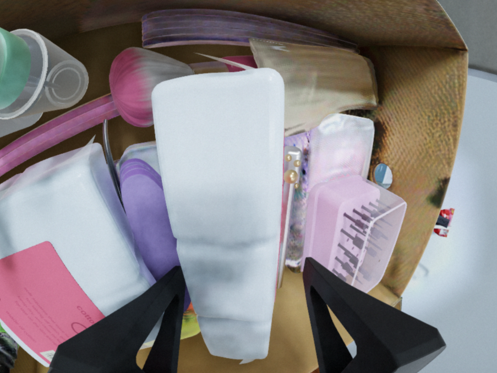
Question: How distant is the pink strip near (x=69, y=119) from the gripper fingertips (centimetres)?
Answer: 11.8

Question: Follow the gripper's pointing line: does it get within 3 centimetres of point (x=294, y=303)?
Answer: no

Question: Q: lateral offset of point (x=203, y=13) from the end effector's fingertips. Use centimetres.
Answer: left by 1.9

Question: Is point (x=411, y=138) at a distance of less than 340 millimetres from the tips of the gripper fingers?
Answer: yes

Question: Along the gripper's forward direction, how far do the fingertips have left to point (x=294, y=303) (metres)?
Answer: 0.031

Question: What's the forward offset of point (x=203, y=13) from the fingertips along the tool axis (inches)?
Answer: 1.5

